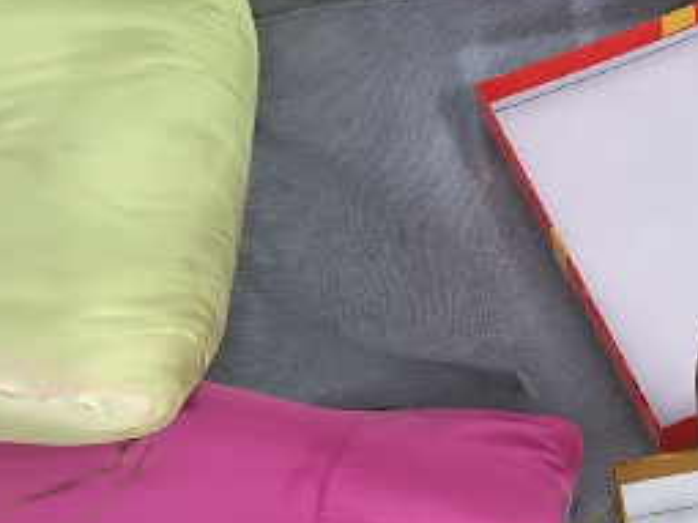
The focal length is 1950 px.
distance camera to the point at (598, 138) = 120 centimetres
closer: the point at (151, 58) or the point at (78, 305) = the point at (78, 305)
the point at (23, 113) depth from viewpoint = 114 centimetres
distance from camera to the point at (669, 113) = 120 centimetres
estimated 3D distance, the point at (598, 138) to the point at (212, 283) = 29 centimetres
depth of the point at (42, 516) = 92 centimetres
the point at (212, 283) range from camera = 103 centimetres
